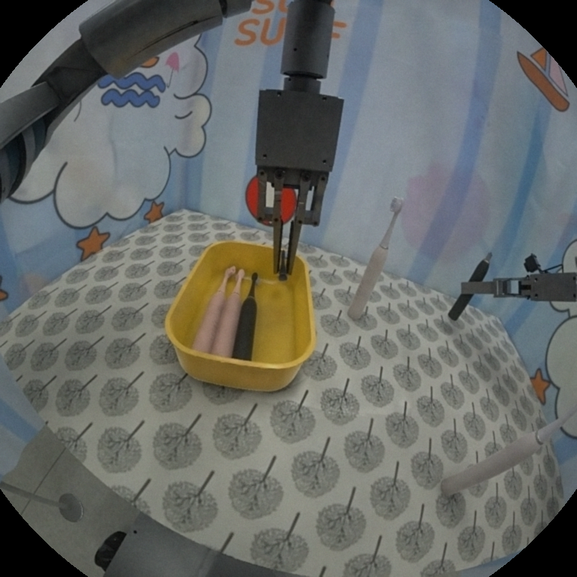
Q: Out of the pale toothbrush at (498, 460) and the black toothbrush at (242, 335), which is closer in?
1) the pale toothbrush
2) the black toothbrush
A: 1) the pale toothbrush
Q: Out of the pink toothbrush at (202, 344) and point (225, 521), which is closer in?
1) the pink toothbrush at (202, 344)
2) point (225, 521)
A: 2) point (225, 521)
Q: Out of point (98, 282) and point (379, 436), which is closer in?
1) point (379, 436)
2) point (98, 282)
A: 1) point (379, 436)
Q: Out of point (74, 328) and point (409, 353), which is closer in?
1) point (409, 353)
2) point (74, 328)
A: 2) point (74, 328)
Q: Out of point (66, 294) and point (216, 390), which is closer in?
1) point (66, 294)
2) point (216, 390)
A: 2) point (216, 390)
